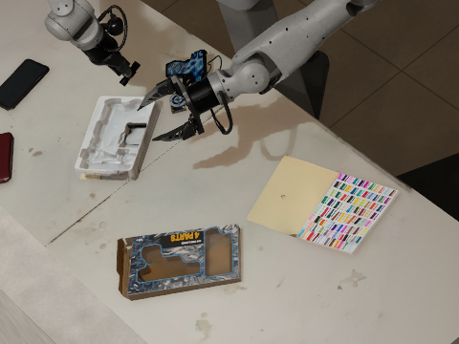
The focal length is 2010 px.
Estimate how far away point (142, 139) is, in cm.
479.6
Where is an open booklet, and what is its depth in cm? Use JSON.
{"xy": [338, 225], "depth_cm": 450.3}
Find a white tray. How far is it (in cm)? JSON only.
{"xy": [115, 122], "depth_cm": 488.8}
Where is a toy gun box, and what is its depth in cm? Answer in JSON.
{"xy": [146, 265], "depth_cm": 458.6}
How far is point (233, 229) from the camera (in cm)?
455.2
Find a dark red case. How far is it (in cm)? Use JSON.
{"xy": [2, 161], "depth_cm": 488.7}
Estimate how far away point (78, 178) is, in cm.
481.2
